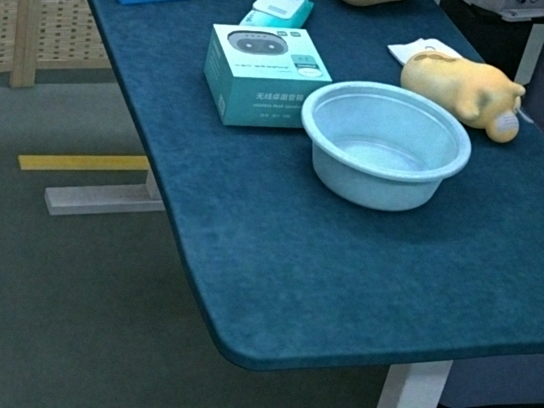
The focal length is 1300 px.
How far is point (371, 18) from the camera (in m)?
2.486
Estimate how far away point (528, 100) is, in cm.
256.2
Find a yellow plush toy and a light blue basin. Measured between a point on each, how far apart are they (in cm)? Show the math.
Yellow plush toy: at (488, 100), depth ≈ 213.7 cm
Light blue basin: at (380, 149), depth ≈ 208.7 cm
Offset across the image ≈ 19.9 cm
Depth offset = 213.7 - 208.7 = 5.0 cm
Distance = sqrt(offset across the image^2 + depth offset^2) = sqrt(19.9^2 + 5.0^2) = 20.5 cm
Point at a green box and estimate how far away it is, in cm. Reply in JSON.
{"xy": [244, 93], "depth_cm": 204.9}
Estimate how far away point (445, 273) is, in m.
1.839
